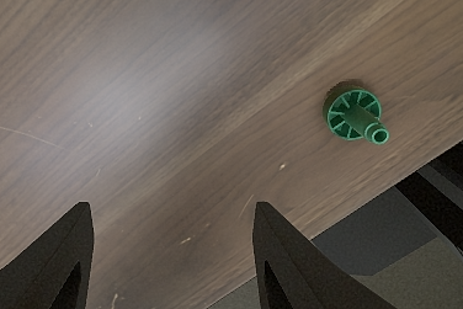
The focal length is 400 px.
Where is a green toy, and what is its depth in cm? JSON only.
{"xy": [342, 112], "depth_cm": 25.3}
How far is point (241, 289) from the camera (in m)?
1.404
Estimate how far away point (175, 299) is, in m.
0.320
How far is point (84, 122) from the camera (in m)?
0.270
